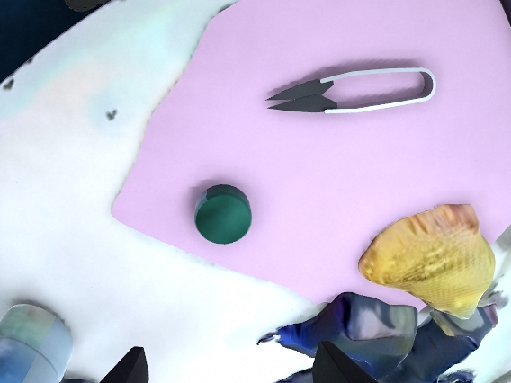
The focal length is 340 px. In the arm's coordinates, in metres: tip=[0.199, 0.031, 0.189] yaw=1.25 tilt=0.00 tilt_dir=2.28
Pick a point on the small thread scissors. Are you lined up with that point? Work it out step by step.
Small thread scissors: at (314, 100)
Going straight down, the gripper lands at: (224, 207)
Error right in the image ≈ 0.049 m
Error up in the image ≈ 0.061 m
Image right, in the arm's axes = (cos(yaw), sin(yaw)) = (cos(1.25), sin(1.25)) = (0.315, 0.949)
Image up, in the arm's axes = (-sin(yaw), cos(yaw)) = (-0.949, 0.315)
Move = error right × image right + error up × image up = 0.049 × (0.315, 0.949) + 0.061 × (-0.949, 0.315) = (-0.042, 0.066) m
Target = tip + move = (0.199, 0.031) + (-0.042, 0.066) = (0.157, 0.097) m
Distance to move = √((-0.042)² + 0.066²) = 0.078 m
Lined up (within 0.02 m)? 0.078 ≥ 0.02, so no
